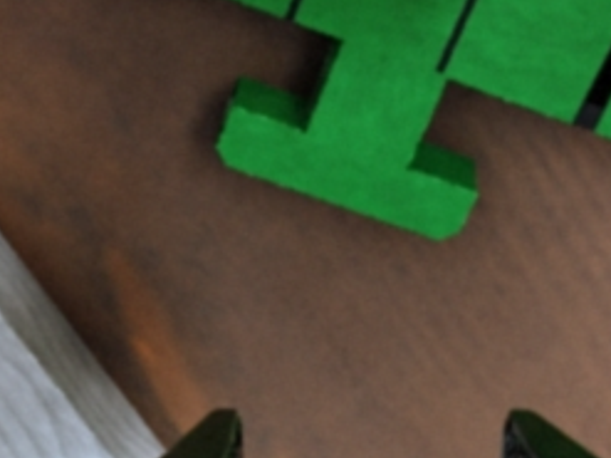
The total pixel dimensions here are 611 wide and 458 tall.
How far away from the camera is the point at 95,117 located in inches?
11.84

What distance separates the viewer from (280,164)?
0.287 meters

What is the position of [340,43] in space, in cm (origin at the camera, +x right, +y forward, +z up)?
(0.6, 27.6, 3.3)

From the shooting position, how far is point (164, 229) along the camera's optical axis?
1.023ft

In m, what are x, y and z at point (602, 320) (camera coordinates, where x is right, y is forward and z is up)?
(0.060, 0.317, -0.019)

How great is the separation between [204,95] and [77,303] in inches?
2.16

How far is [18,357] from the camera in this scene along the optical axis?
0.304m

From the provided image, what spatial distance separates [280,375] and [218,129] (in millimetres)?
58

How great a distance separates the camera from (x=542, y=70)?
10.83 inches

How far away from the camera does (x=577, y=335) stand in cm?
31.9

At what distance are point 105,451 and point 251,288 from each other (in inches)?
1.73

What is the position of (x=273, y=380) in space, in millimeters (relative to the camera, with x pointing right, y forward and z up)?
(-7, 328, -32)

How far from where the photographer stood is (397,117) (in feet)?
0.922

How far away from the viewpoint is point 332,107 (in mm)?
281

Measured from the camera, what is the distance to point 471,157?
0.300 metres
